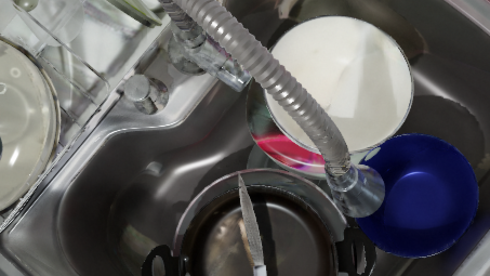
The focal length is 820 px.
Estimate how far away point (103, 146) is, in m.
0.825
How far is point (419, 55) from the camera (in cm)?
95.2
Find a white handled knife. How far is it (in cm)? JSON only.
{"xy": [253, 236], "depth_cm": 86.6}
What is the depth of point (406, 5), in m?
0.869
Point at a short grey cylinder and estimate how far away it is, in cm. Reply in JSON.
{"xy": [143, 95], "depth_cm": 75.4}
